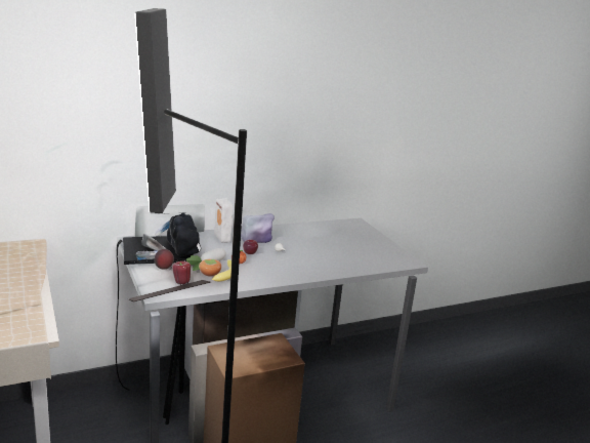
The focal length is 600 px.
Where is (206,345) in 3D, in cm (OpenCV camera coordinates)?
(-34.7, 48.6, 239.4)

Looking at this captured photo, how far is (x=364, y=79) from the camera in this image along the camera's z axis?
284.2 cm

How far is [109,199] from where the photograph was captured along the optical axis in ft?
8.39

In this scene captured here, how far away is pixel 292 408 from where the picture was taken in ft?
7.60

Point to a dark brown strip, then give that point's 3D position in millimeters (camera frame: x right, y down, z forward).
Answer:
(132,298), at (-559, 267, 2118)

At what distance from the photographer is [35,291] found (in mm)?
2079

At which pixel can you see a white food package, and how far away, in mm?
(226,208), 2581 mm

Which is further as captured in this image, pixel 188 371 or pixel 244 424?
pixel 188 371

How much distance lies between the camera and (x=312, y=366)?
3086 mm

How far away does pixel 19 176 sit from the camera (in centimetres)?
238.5

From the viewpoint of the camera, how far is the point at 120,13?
2.31m

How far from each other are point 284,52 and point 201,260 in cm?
97.7

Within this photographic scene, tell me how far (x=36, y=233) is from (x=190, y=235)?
62.3 cm

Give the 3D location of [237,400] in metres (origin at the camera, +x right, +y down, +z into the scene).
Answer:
(-0.208, 0.645, 2.188)

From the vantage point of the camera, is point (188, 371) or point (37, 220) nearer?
point (37, 220)

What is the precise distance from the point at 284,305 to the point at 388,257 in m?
0.51

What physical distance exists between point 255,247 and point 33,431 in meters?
1.17

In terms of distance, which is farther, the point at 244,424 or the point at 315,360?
the point at 315,360

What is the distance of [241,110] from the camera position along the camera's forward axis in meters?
2.65

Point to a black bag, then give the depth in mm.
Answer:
(183,240), 2400 mm
